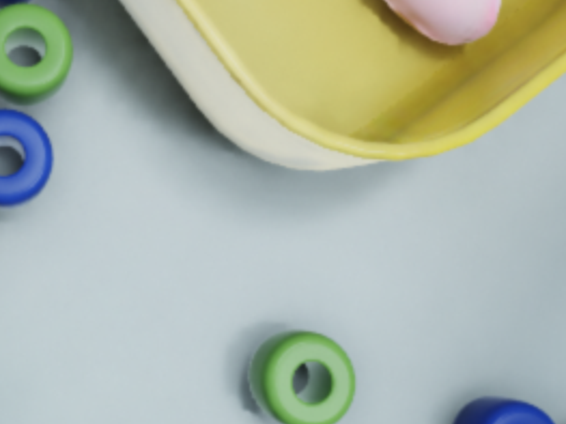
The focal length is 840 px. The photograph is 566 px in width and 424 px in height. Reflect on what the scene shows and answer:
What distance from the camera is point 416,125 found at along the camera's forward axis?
26.7 centimetres

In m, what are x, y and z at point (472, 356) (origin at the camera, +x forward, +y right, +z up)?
(0.283, 0.058, -0.045)

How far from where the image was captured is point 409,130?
0.267 metres

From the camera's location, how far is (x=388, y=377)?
0.895 feet

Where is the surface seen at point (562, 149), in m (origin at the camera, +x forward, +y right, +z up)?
(0.300, 0.091, 0.021)

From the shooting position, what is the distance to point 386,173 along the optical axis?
0.916 feet

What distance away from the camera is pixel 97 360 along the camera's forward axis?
244 millimetres

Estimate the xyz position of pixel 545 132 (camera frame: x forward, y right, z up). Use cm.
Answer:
(29.9, 8.5, 2.7)

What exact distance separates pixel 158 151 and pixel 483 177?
10.8 centimetres

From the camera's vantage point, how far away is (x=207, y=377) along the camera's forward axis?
0.255 metres

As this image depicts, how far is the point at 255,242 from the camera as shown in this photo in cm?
26.3

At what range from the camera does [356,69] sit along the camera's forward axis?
27.6 cm

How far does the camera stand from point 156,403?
24.9cm
